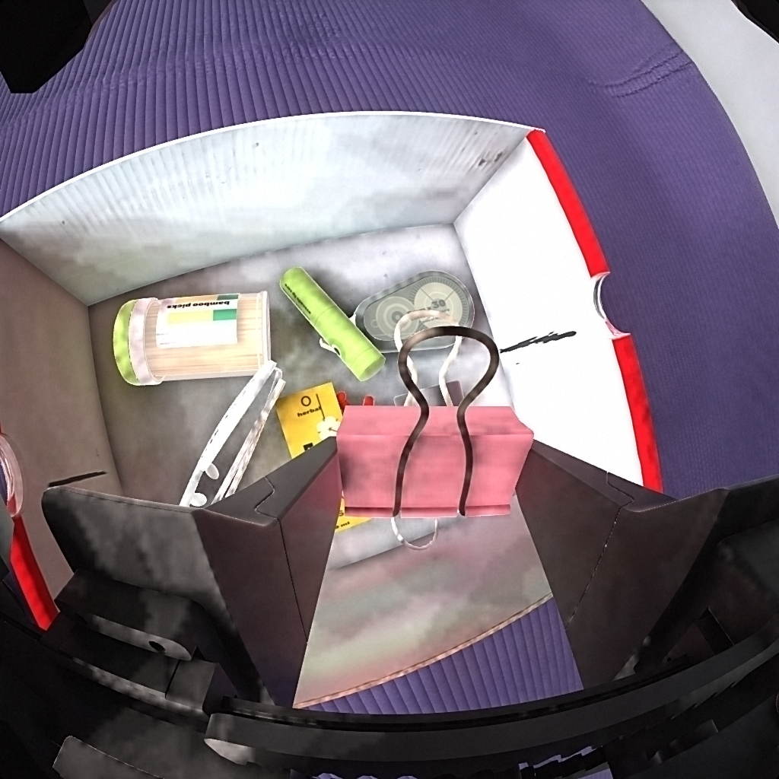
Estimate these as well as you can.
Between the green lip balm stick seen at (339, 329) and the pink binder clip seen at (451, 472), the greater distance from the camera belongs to the green lip balm stick.
